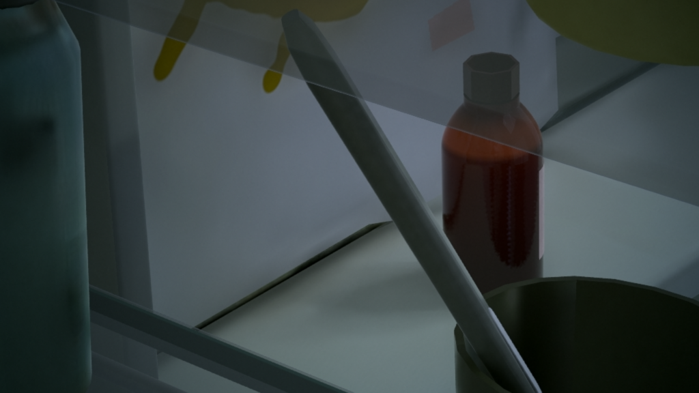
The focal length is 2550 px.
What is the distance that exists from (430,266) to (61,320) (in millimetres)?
183

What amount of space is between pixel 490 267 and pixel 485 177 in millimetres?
42

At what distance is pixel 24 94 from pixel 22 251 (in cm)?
4.6

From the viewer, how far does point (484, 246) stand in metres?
1.062

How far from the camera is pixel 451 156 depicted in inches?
41.44

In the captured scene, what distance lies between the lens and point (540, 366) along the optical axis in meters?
0.598

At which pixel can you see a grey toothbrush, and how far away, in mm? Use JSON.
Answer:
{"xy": [443, 269], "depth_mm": 543}

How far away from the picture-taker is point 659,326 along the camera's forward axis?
0.584 m

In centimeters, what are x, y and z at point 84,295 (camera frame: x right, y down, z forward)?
(-7.3, 2.7, 70.3)

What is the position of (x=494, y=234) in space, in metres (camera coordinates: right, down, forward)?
(0.060, 0.016, 1.058)

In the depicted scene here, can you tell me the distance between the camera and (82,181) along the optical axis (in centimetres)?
69.2

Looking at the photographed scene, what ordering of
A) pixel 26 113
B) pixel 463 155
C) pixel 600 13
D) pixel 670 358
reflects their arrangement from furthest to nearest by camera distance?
pixel 463 155, pixel 26 113, pixel 670 358, pixel 600 13

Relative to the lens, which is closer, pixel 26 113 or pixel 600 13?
pixel 600 13

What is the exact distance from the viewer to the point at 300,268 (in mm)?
1103

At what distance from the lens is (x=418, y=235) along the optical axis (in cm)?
53.9

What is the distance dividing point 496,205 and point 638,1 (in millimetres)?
588

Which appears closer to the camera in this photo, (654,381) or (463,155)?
(654,381)

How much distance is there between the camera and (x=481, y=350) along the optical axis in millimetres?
553
